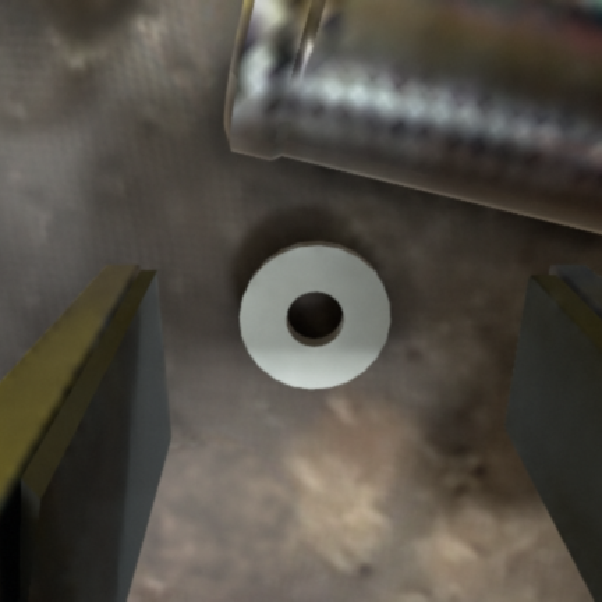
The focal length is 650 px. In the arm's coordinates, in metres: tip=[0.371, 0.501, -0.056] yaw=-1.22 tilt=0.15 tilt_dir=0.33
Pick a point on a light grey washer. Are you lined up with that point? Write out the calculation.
Light grey washer: at (262, 293)
Where the gripper would land: (328, 294)
Offset right in the image ≈ -0.011 m
Offset up in the image ≈ 0.000 m
Image right, in the arm's axes = (cos(yaw), sin(yaw)) = (cos(-1.22), sin(-1.22)) = (0.344, -0.939)
Image up, in the arm's axes = (-sin(yaw), cos(yaw)) = (0.939, 0.344)
Move = offset right · image right + offset up · image up = -0.011 · (0.344, -0.939) + 0.000 · (0.939, 0.344) = (-0.004, 0.010) m
Goal = tip + move = (0.371, 0.501) + (-0.004, 0.010) = (0.367, 0.511) m
Distance to move = √((-0.004)² + 0.010²) = 0.011 m
Lined up (within 0.02 m)? 0.011 < 0.02, so yes
